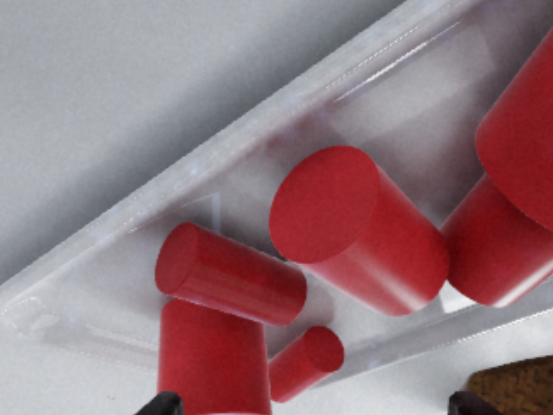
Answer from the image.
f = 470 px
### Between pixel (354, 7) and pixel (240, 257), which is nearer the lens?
pixel (354, 7)

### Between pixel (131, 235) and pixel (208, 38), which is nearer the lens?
pixel (208, 38)

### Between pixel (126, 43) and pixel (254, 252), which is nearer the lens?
pixel (126, 43)

